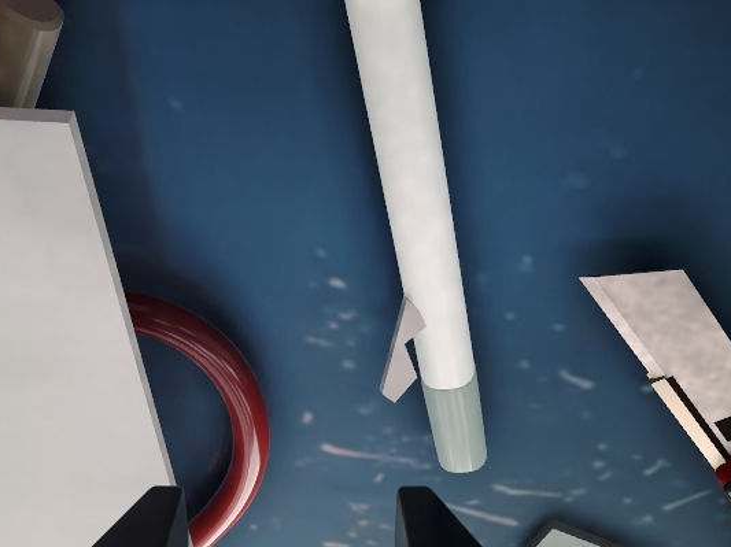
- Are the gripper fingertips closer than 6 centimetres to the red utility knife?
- No.
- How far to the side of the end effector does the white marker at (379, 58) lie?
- Right 1.3 centimetres.
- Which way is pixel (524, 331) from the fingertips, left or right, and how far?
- Right 4.7 centimetres.
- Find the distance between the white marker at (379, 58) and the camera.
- 16.1 centimetres.
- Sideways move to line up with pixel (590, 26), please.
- Right 4.9 centimetres.
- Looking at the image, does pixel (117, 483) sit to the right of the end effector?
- No.
